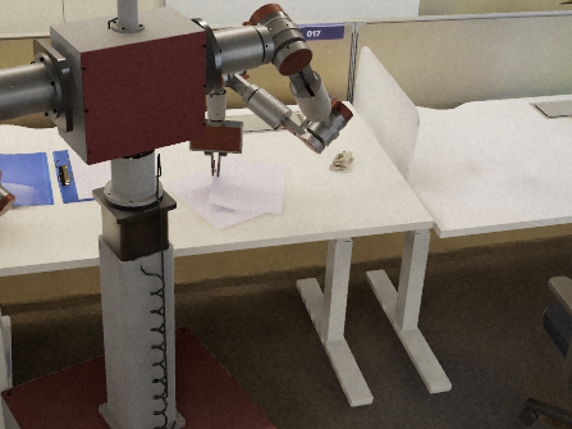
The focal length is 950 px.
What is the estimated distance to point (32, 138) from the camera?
301.2cm

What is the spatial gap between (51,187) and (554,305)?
1516mm

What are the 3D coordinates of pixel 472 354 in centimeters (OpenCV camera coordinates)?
(66.3, 49.4, 337.8)

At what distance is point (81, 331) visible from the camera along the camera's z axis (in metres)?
3.397

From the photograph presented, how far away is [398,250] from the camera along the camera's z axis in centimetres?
382.0

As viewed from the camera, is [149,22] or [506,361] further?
[506,361]

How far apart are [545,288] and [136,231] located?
205.0 centimetres

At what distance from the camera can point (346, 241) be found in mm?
3146

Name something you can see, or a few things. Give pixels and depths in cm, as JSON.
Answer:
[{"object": "pale lavender sheet", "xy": [250, 179], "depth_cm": 285.3}]

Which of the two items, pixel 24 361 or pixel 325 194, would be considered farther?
pixel 24 361

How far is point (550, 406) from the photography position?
9.919ft

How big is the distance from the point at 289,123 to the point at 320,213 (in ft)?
0.950

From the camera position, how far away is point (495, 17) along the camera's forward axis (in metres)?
3.369

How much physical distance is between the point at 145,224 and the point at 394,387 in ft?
4.348

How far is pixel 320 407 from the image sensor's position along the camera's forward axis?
3.120m

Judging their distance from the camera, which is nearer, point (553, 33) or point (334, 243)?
point (334, 243)

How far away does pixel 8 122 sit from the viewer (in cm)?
311.5

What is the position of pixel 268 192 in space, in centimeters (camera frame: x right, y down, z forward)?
(-5.2, -6.4, 279.4)
